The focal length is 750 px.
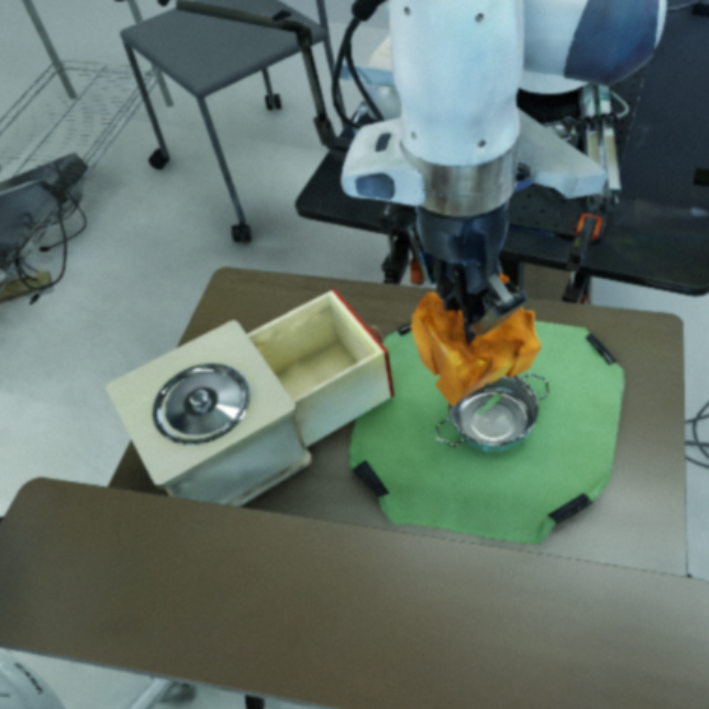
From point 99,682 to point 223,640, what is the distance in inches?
38.73

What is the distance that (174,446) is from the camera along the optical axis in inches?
29.89

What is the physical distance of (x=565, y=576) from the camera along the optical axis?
60.4cm

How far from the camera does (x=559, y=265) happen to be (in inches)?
38.68

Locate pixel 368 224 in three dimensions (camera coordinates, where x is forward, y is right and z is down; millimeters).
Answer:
(1072, 23, -185)

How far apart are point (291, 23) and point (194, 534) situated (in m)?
0.697

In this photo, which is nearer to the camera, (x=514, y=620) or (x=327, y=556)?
(x=514, y=620)

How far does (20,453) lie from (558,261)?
1362 millimetres

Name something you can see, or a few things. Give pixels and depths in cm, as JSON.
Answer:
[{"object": "cream box", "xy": [321, 346], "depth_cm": 92.9}, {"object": "silver pot", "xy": [505, 434], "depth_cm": 83.5}, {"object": "silver lid", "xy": [212, 385], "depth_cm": 79.5}, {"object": "side chair", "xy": [209, 53], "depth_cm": 193.0}]

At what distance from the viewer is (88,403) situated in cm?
187.0

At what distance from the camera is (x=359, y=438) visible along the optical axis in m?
0.862

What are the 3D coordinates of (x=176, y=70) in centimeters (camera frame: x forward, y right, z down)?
(189.7, -42.8, -69.6)

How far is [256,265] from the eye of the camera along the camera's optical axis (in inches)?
82.43

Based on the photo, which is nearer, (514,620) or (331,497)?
(514,620)

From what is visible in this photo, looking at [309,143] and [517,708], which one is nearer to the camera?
[517,708]

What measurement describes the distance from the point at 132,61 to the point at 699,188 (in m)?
1.639

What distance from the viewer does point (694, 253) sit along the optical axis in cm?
95.0

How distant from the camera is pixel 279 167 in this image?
235.4 centimetres
